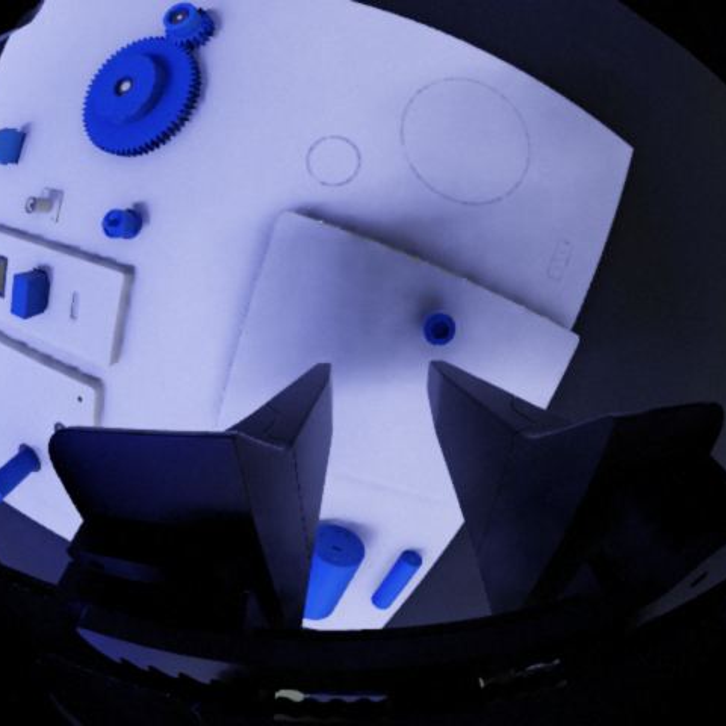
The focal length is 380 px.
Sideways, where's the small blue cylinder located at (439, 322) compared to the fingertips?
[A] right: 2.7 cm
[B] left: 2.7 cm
A
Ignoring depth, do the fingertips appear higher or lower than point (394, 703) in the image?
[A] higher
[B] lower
A
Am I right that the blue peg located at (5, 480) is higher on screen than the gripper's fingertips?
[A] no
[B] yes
A
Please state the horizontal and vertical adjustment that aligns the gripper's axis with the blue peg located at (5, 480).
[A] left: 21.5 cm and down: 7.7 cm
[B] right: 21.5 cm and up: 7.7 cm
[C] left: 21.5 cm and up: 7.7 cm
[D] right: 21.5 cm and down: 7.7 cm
A
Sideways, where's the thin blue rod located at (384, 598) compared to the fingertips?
right: 1.5 cm
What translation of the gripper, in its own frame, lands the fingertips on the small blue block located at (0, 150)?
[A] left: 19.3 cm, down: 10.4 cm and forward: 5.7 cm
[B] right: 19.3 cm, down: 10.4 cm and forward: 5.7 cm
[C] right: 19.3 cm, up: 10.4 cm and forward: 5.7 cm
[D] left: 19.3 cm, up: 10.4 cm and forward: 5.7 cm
D
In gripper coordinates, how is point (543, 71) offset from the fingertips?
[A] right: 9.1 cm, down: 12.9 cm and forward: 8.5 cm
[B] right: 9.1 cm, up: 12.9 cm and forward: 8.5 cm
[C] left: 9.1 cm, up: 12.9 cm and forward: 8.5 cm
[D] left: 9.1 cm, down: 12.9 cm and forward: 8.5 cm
B
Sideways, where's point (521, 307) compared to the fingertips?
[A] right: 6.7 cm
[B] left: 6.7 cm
A
